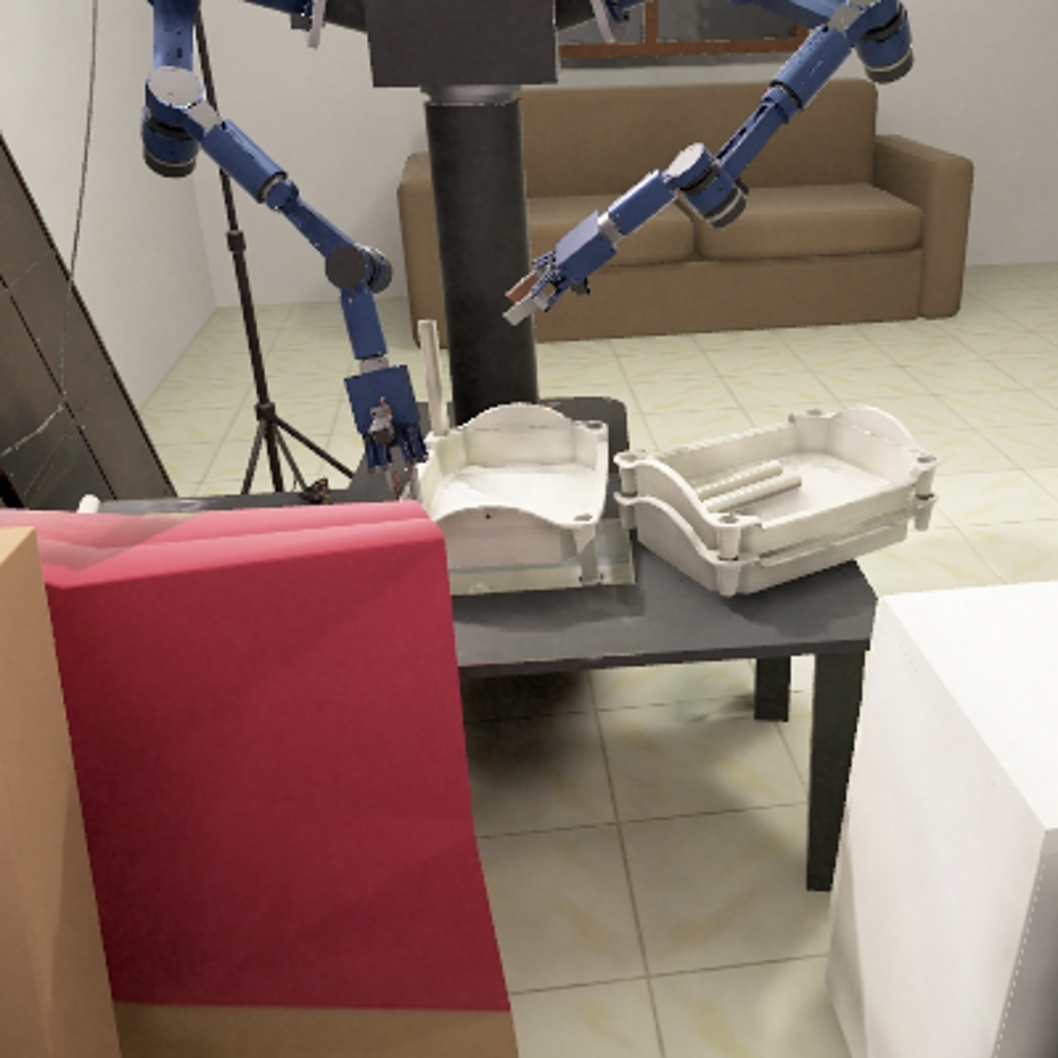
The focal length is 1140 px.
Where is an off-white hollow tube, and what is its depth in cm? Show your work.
Pixel: (429, 326)
Opposite edges: (426, 320), (441, 435)
Apparent size = sqrt((441 - 426)**2 + (435 - 320)**2) = 116 px
Actual size ~ 18.0 cm
Distance = focal length * actual size / apparent size = 1140 * 18.0 / 116 = 176.9 cm
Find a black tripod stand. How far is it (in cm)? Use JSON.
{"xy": [268, 408], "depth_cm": 228.6}
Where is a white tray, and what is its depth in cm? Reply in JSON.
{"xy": [850, 466], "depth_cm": 173.3}
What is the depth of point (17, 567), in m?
0.976
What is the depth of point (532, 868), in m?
1.638
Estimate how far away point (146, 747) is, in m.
1.162
